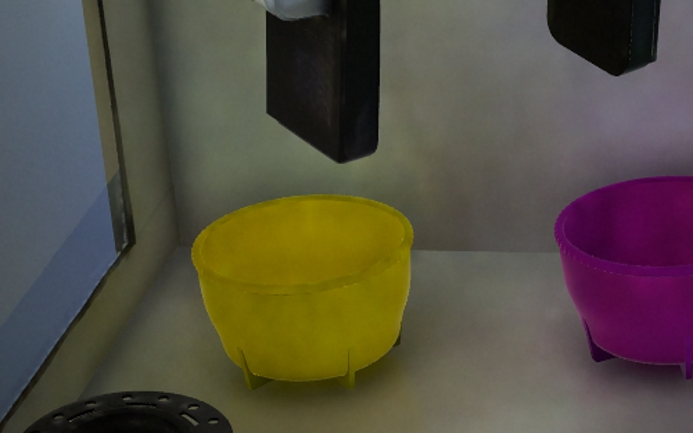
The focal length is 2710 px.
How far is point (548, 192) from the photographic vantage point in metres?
0.771

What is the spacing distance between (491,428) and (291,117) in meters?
0.262

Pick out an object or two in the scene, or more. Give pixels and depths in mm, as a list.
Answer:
- yellow cup [275, 279]: 747 mm

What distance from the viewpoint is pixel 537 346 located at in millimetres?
726

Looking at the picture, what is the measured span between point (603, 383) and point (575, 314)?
4.2 centimetres

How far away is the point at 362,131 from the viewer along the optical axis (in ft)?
1.413

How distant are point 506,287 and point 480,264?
0.018 m

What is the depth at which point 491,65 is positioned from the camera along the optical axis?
0.759 meters

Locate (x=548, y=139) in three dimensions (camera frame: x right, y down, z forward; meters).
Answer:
(0.057, -0.022, 0.764)

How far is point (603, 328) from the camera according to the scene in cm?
70.0

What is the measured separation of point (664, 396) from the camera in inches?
27.33

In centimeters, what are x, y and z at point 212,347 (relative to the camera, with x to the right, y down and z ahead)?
(-3.7, 3.6, 74.3)

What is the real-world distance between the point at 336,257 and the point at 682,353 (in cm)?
10.6

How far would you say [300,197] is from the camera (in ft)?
2.433

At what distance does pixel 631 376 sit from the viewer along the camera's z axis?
2.315ft

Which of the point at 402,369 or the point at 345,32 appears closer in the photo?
the point at 345,32

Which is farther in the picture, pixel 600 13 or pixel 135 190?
pixel 135 190

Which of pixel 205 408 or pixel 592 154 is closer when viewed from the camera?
pixel 205 408
